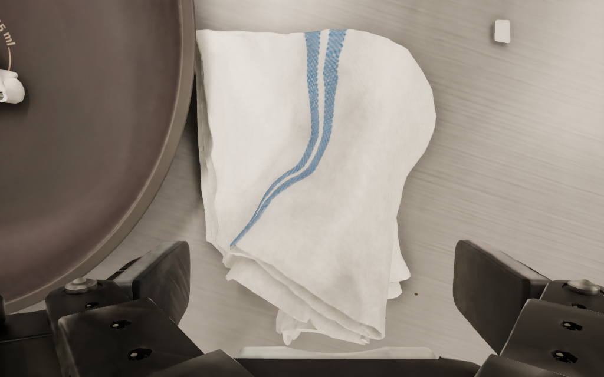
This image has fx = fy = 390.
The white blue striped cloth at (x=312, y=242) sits 15.6 centimetres from the camera.
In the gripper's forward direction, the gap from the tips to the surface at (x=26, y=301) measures 7.1 centimetres.
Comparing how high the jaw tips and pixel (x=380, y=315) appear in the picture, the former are higher.
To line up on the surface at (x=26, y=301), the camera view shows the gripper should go down.
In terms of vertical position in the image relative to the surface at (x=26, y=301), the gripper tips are further up.
